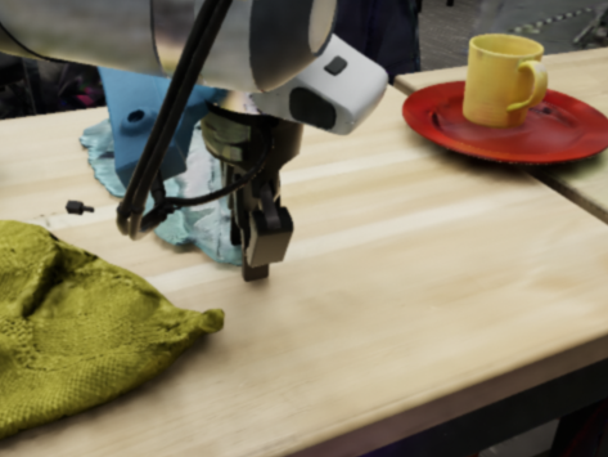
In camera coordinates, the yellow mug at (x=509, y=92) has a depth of 0.782 metres.
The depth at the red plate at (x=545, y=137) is 0.795 metres.
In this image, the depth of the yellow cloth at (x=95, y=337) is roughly 0.478 metres.
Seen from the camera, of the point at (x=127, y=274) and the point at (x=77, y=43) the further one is the point at (x=127, y=274).
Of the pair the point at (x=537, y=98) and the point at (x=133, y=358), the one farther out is the point at (x=537, y=98).
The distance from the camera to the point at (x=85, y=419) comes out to 0.424 metres.
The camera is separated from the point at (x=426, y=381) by 0.455 metres.
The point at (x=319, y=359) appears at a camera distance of 0.472 metres.
